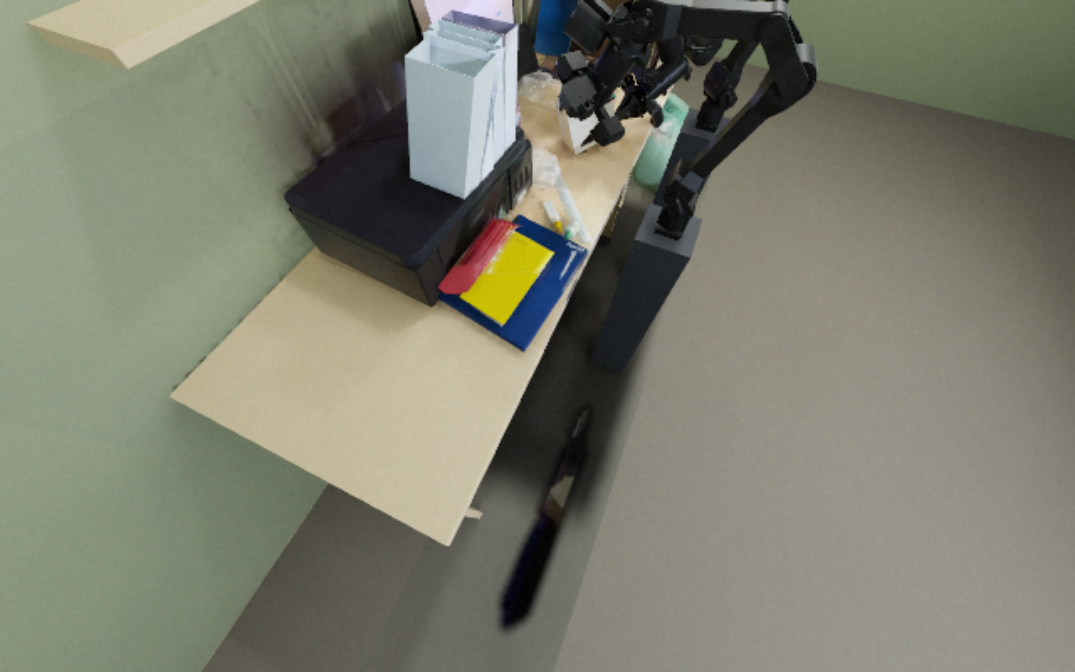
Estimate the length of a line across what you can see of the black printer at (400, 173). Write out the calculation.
True size ≈ 34.4 cm
Edge pixels: (356, 136), (476, 235)
Size in pixels = √((476 − 356)² + (235 − 136)²) = 156 px
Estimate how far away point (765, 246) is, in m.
1.862
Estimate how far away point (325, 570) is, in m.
1.160
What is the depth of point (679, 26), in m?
0.552
